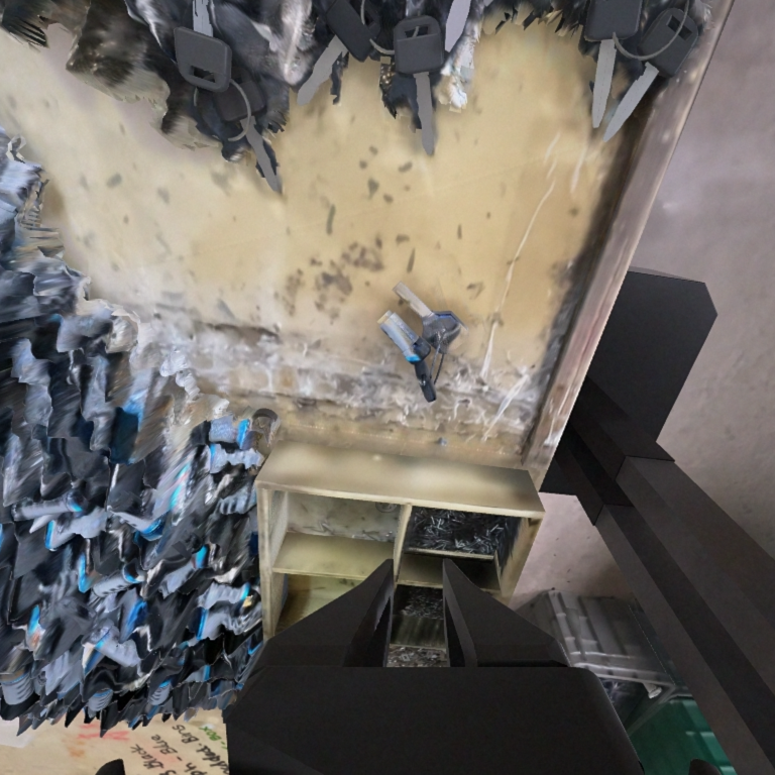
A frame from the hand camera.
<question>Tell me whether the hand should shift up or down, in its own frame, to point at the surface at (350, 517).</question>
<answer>down</answer>
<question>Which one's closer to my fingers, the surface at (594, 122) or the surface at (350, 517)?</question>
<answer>surface at (350, 517)</answer>
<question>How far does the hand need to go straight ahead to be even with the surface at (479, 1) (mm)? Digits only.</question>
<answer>39</answer>
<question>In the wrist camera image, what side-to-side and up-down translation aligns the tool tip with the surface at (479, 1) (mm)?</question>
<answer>25 to the right and 232 up</answer>
